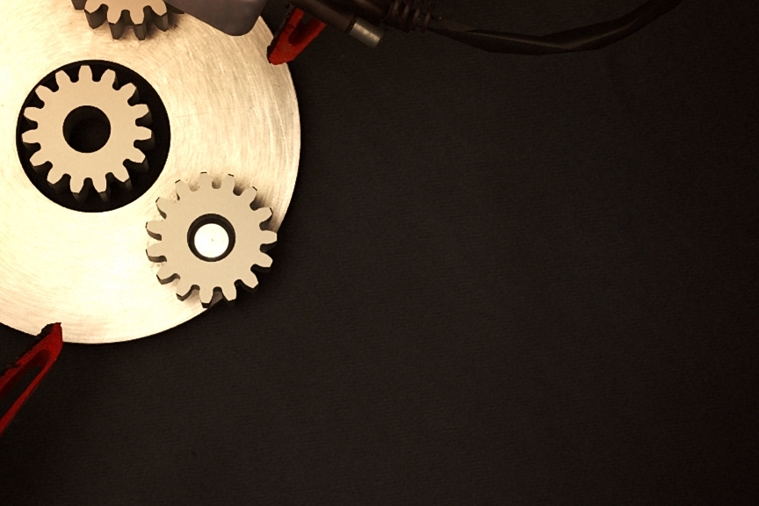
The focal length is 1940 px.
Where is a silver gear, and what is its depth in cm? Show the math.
Pixel: (216, 277)
Edge pixels: (149, 220), (270, 257)
Apparent span = sqrt((270 - 149)^2 + (257 - 220)^2) = 127 px
Physical span: about 4.0 cm
Distance = focal length * physical span / apparent span = 1940 * 4.0 / 127 = 61.1 cm
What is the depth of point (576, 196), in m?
0.66
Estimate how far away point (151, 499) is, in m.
0.64
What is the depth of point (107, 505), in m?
0.64
